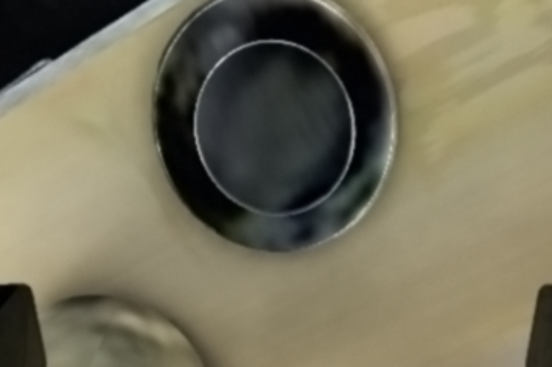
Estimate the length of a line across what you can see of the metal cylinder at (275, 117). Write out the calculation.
Actual span ≈ 8.2 cm
Opposite edges: (151, 117), (396, 117)
Span in pixels = 396 - 151 = 245 px
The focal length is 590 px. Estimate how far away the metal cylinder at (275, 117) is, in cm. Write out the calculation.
Distance = focal length × actual span / span in pixels = 590 × 8.2 / 245 = 19.7 cm
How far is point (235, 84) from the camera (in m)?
0.19
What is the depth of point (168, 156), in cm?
20.2
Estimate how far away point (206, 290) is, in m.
0.23
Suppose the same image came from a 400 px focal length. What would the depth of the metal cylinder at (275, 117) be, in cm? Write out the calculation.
Distance = focal length × actual span / span in pixels = 400 × 8.2 / 245 = 13.4 cm
